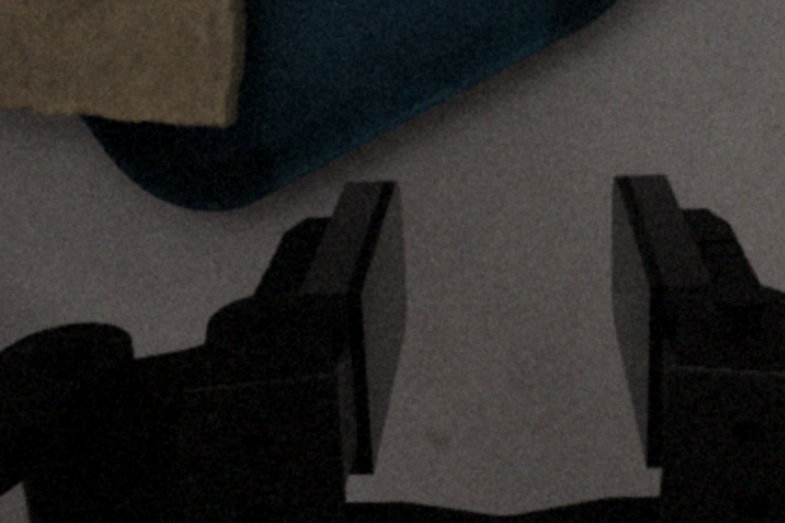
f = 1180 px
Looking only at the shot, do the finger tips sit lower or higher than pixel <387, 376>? higher
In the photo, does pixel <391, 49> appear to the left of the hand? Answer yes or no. yes
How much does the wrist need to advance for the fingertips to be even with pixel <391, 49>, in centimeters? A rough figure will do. about 18 cm
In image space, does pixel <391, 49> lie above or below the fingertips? above
